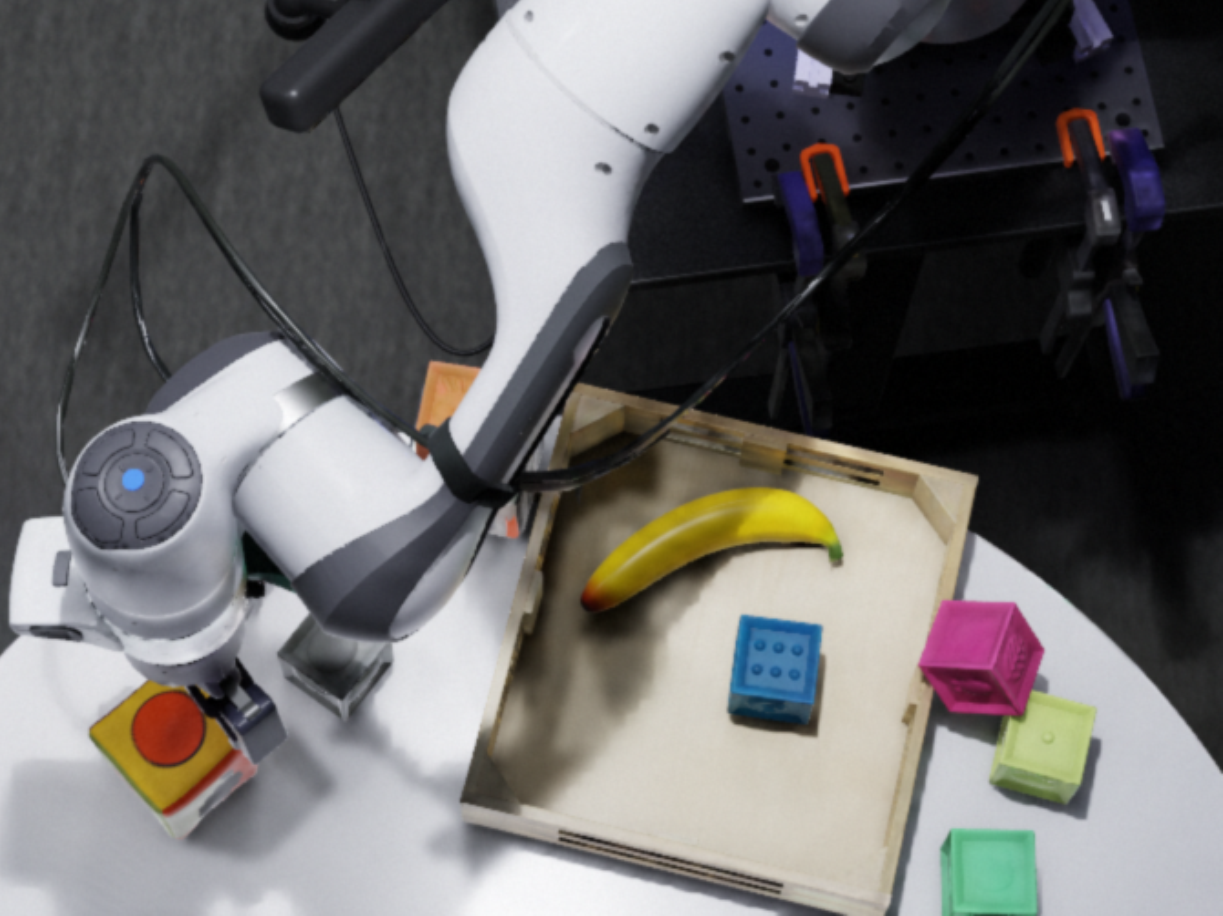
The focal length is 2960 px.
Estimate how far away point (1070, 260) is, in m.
2.124
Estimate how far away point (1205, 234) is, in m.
2.902
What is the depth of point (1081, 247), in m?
2.109
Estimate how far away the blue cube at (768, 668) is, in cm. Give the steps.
Real span: about 5.6 cm
Edges: (732, 664), (817, 674)
Span in the image = sqrt((817 - 732)^2 + (674 - 664)^2) = 86 px
Distance from the camera = focal length * real span / span in the image = 2960 * 5.6 / 86 = 192.7 cm
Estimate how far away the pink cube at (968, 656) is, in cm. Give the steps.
Real span: about 8.1 cm
Edges: (921, 654), (1040, 660)
Span in the image = sqrt((1040 - 921)^2 + (660 - 654)^2) = 119 px
Distance from the camera = focal length * real span / span in the image = 2960 * 8.1 / 119 = 201.5 cm
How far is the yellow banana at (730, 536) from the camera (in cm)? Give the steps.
Real span: about 15.6 cm
Edges: (600, 564), (825, 516)
Span in the image = sqrt((825 - 600)^2 + (564 - 516)^2) = 230 px
Distance from the camera = focal length * real span / span in the image = 2960 * 15.6 / 230 = 200.8 cm
